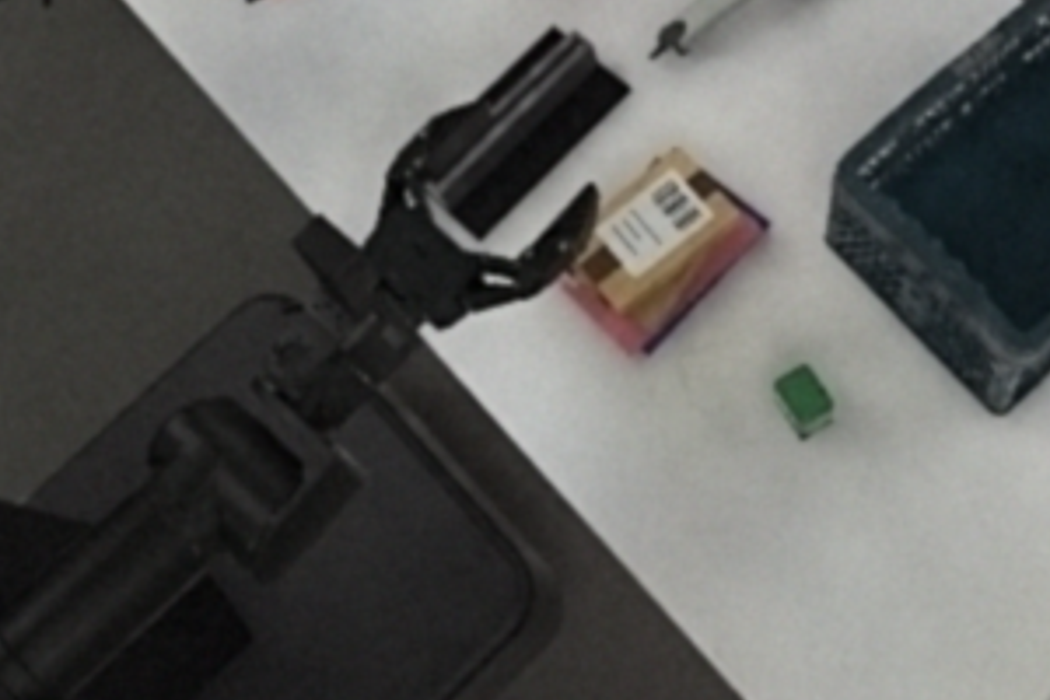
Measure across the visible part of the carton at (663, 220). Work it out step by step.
Real size ≈ 13.6 cm
Edges: (589, 279), (712, 182)
Size in the image = √((712 - 589)² + (279 - 182)²) = 157 px
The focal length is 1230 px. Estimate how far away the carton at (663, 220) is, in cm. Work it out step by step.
Depth = focal length · real size / size in the image = 1230 · 13.6 / 157 = 106.5 cm
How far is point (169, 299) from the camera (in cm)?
208.2
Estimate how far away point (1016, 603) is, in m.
0.96
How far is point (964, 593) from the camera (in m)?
0.97
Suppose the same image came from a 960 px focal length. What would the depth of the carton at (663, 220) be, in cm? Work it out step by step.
Depth = focal length · real size / size in the image = 960 · 13.6 / 157 = 83.2 cm
